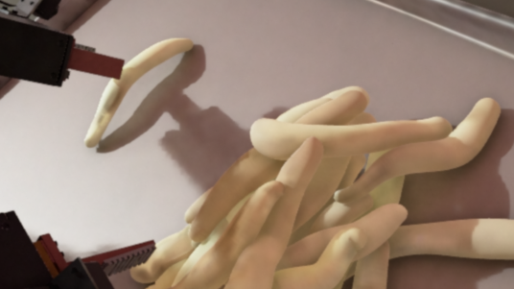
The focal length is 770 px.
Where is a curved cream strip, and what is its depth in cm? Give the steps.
Location: (107, 108)
Opposite edges: (91, 125), (176, 38)
Apparent size = sqrt((176 - 91)**2 + (125 - 38)**2) = 122 px
Real size ~ 12.2 cm
Distance = focal length * real size / apparent size = 770 * 12.2 / 122 = 77.0 cm
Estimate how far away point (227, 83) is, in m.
0.734
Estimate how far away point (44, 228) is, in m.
0.720
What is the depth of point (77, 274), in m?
0.419
